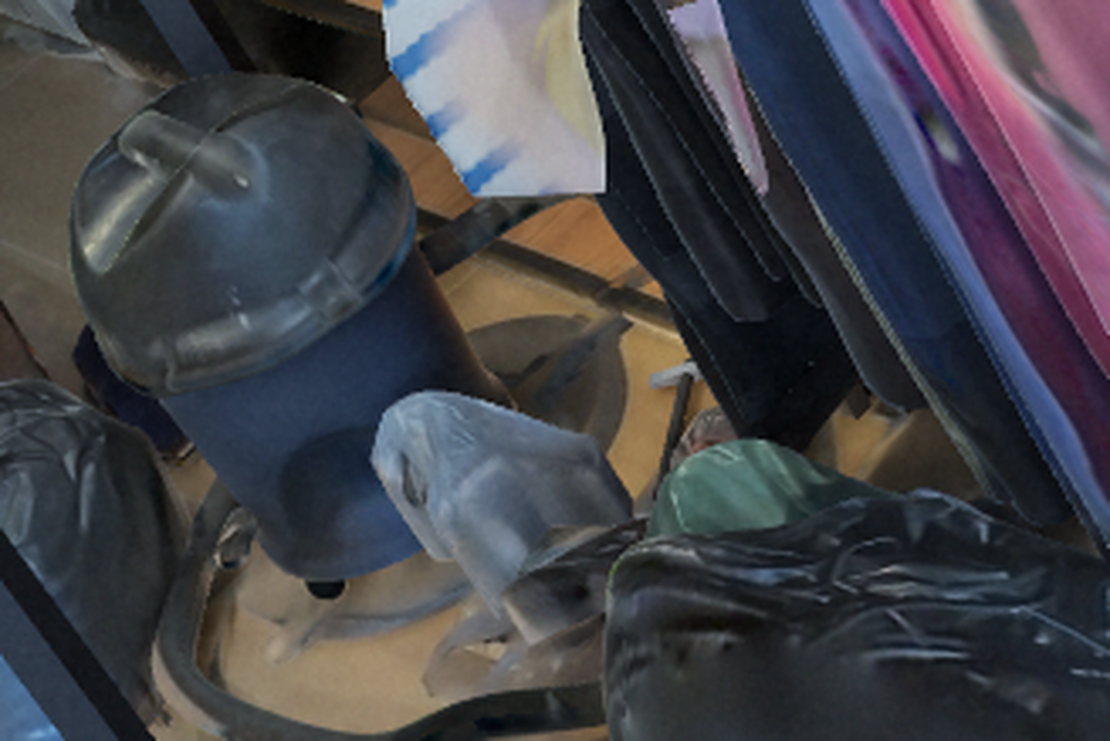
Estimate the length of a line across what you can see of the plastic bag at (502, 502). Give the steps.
Real size: about 15.7 cm
Edge pixels: (448, 561), (571, 430)
Apparent size = sqrt((571 - 448)^2 + (561 - 430)^2) = 180 px
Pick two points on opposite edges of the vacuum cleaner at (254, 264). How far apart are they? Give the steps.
Real size: about 46.8 cm
Edge pixels: (161, 95), (414, 554)
Apparent size = sqrt((414 - 161)^2 + (554 - 95)^2) = 524 px
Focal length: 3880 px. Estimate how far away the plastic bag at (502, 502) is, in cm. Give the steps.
Depth = focal length * real size / apparent size = 3880 * 15.7 / 180 = 338.4 cm
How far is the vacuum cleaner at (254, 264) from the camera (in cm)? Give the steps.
Depth = focal length * real size / apparent size = 3880 * 46.8 / 524 = 346.5 cm
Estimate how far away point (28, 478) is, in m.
3.57
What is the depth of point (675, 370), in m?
3.55
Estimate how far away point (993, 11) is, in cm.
234.4
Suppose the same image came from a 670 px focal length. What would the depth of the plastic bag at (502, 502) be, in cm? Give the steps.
Depth = focal length * real size / apparent size = 670 * 15.7 / 180 = 58.4 cm
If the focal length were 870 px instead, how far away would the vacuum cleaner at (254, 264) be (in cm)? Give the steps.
Depth = focal length * real size / apparent size = 870 * 46.8 / 524 = 77.7 cm
